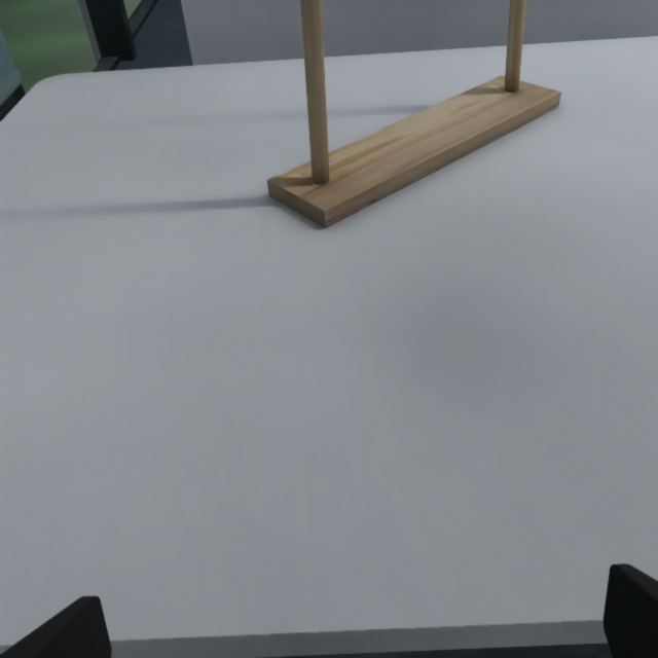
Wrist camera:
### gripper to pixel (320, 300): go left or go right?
left

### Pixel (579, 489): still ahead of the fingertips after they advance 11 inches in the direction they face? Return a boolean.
false

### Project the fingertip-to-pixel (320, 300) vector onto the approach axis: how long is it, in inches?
13.5 inches

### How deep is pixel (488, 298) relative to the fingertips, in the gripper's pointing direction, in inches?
13.3 inches

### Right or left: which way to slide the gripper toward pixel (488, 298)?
right

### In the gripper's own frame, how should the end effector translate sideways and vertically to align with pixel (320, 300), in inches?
left by 0.7 inches and down by 2.2 inches

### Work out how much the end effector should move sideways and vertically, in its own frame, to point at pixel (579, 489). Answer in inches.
right by 4.8 inches and down by 4.2 inches

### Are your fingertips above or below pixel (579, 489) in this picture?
below

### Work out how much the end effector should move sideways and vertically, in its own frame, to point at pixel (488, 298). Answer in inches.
right by 4.0 inches and down by 2.0 inches

